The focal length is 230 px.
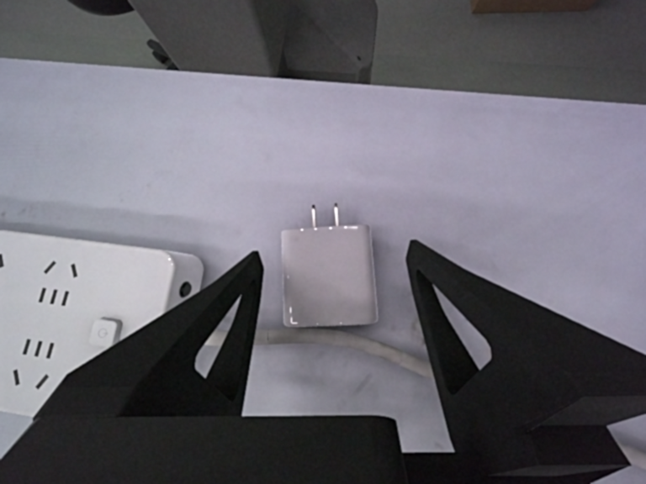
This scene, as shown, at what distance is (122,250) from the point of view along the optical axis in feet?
0.391

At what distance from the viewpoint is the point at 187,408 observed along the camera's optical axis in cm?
6.2

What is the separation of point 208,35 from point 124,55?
3.638 feet

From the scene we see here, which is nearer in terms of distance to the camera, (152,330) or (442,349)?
(152,330)

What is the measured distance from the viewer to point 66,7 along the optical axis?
3.443 feet

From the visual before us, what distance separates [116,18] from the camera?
1026 mm

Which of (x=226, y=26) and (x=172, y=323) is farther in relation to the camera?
(x=226, y=26)

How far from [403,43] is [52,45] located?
5.018 feet

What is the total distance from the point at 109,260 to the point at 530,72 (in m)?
1.368

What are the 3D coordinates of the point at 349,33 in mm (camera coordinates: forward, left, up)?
(502, -58, 456)

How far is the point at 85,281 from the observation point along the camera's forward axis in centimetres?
11.7

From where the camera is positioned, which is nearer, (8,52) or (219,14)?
(219,14)

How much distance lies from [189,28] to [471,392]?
0.463 metres

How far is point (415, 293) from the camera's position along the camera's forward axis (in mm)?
108

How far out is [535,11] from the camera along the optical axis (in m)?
0.925

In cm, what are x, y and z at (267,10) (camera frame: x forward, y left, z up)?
(30.9, 7.4, 31.1)

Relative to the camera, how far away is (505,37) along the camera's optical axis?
91.9 cm
